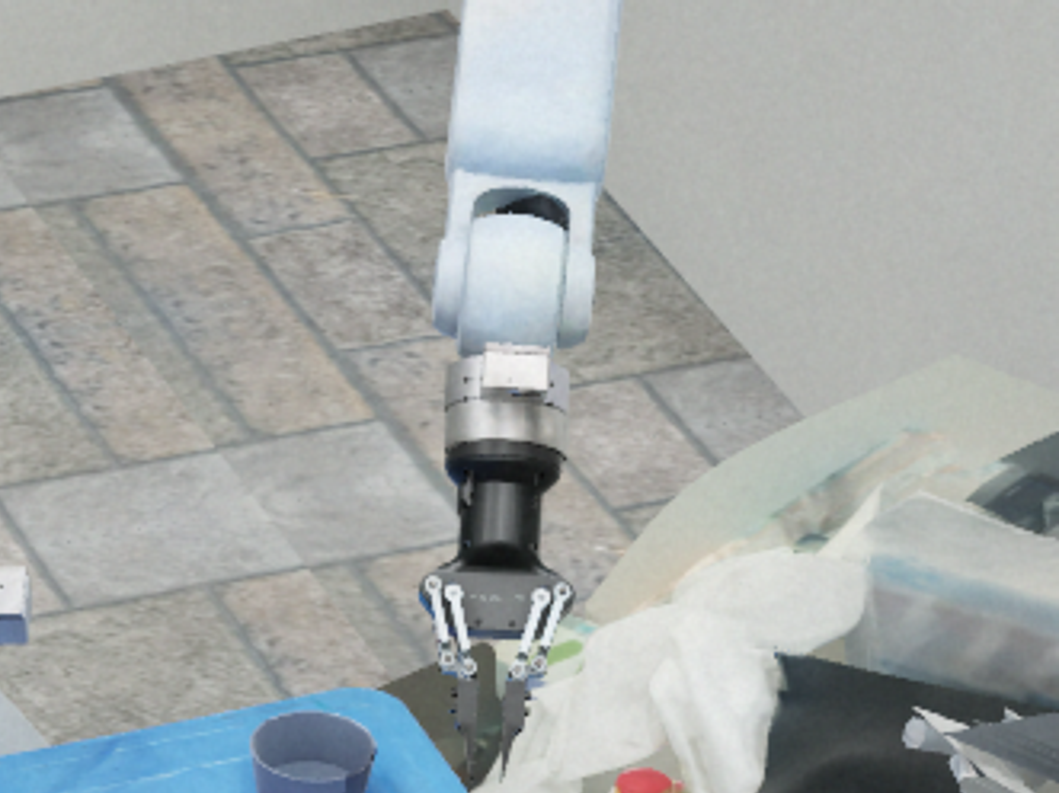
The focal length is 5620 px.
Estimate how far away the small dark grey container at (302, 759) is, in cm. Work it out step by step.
True size ≈ 7.4 cm
Edges: (252, 767), (371, 767)
Apparent size = 371 − 252 = 119 px
Distance from the camera = focal length × true size / apparent size = 5620 × 7.4 / 119 = 349.5 cm
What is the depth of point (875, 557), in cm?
403.1
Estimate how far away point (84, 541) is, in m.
4.685
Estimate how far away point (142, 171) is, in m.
5.236
